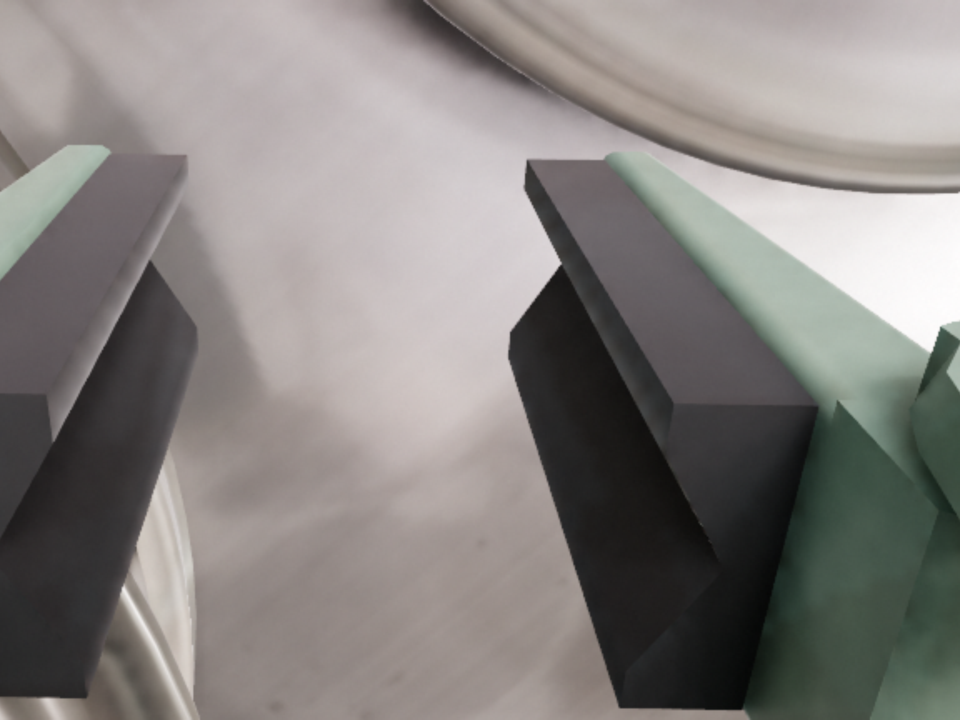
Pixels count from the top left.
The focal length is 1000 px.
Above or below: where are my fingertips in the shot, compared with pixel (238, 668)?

Above.

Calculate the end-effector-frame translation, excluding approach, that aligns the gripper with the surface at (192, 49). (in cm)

3.1 centimetres left, 0.5 centimetres up.

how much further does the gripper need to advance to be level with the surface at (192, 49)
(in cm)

Roughly 10.1 centimetres.

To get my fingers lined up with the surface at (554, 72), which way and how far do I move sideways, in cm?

3.5 centimetres right.

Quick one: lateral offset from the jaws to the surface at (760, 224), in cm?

9.5 centimetres right.

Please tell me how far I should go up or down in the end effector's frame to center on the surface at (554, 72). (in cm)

0.3 centimetres up.

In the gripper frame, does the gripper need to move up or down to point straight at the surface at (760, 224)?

Down.

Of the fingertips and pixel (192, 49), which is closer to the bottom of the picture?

The fingertips.

